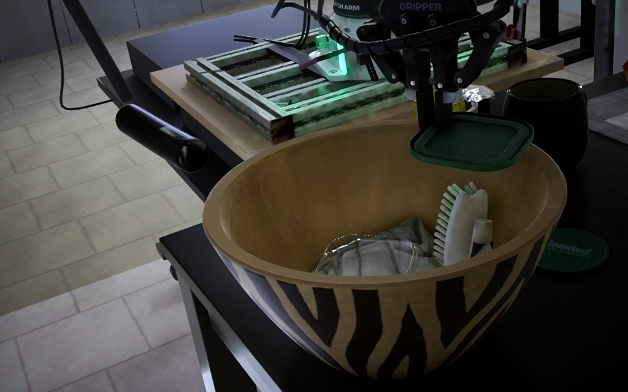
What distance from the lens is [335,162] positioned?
2.688 feet

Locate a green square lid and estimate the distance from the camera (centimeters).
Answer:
(498, 139), 68.1 centimeters

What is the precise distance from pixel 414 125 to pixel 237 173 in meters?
0.190

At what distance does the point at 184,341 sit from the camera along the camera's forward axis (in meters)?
2.039

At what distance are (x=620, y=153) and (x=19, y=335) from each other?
5.640 ft

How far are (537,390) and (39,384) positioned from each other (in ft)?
5.239

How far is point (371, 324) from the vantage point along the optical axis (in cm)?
58.5

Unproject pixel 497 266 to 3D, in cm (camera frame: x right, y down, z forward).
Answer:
(13.1, 5.1, 56.5)

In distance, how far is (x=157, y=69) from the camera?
1.830 m

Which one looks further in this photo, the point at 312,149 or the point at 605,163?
the point at 605,163

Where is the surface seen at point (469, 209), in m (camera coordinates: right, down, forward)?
(0.144, 0.013, 0.731)

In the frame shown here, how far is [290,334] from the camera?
0.663m

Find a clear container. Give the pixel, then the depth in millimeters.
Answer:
(330, 263), 737 millimeters

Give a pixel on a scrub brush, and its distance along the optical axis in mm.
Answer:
[455, 231], 735 mm

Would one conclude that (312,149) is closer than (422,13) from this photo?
No

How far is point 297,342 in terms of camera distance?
672mm

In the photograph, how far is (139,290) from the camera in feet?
7.524

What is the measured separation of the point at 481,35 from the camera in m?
0.638

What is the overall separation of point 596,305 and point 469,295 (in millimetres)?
232
